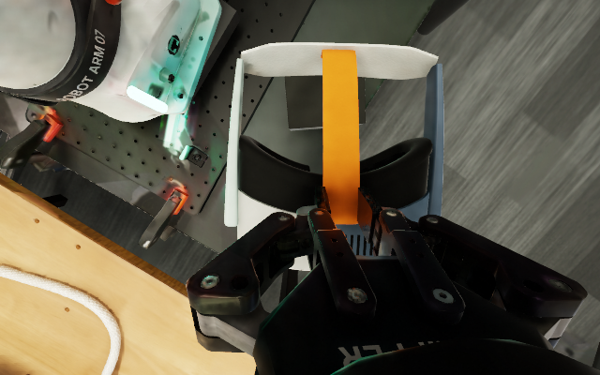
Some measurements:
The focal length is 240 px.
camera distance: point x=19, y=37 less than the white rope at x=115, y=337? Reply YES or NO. YES
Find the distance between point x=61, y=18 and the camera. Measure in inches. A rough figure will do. 7 in
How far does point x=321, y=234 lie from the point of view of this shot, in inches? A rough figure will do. 4 in
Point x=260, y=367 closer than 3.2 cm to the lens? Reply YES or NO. NO
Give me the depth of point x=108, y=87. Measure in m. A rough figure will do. 0.25 m
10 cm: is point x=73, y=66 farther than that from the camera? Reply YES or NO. YES
